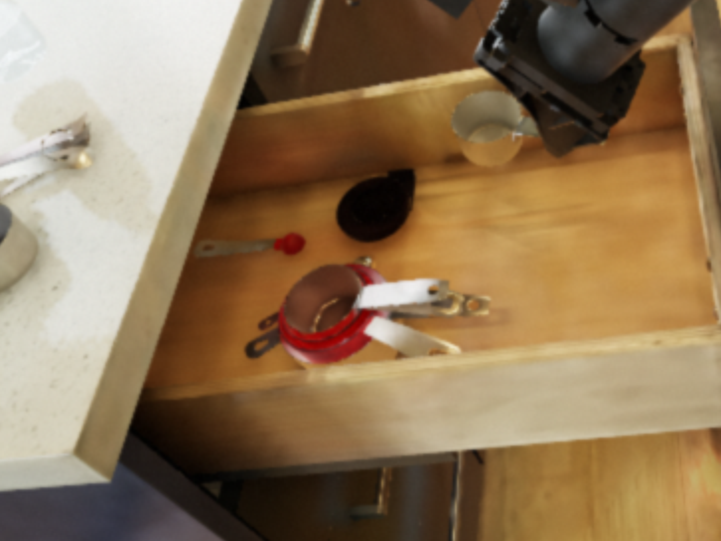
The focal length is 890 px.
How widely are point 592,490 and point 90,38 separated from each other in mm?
952

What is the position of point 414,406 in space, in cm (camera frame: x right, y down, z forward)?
(3.5, 8.4, 56.3)

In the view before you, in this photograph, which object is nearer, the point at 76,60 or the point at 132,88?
the point at 132,88

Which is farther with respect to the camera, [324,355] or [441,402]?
[324,355]

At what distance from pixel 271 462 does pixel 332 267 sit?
141 mm

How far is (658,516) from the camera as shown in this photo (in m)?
1.261

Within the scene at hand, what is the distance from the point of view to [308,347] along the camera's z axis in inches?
25.02

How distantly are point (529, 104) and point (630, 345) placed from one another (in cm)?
18.3

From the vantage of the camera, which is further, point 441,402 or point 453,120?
point 453,120

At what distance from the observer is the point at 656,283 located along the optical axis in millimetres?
602

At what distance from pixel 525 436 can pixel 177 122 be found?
32.5 cm

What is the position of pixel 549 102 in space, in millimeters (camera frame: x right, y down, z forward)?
(119, -106, 545)

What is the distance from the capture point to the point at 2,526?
2.184 ft

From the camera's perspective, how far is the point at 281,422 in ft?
1.962

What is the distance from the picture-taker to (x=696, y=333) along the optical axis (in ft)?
1.556

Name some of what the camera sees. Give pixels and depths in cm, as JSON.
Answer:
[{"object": "small metal measuring cup", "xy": [489, 128], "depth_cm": 68.4}]

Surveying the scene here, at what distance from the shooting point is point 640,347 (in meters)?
0.482

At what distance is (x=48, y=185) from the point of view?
657 mm
